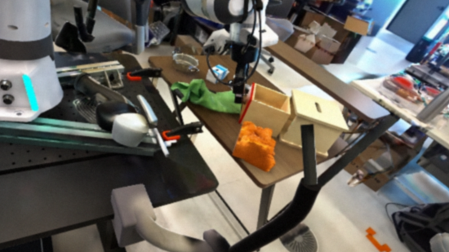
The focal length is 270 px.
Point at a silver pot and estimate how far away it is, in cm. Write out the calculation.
Pixel: (188, 64)
Edge pixels: (172, 59), (197, 65)
Size in the image = √((197 − 172)² + (65 − 59)²) = 26 px
Actual size ≈ 9.0 cm
Depth = focal length × actual size ÷ size in the image = 270 × 9.0 ÷ 26 = 93.5 cm
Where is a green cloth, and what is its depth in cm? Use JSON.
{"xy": [183, 89], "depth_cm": 87.6}
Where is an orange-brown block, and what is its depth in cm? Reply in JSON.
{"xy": [259, 156], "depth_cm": 67.0}
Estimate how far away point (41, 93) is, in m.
0.514
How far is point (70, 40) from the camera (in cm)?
79.4
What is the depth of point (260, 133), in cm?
70.3
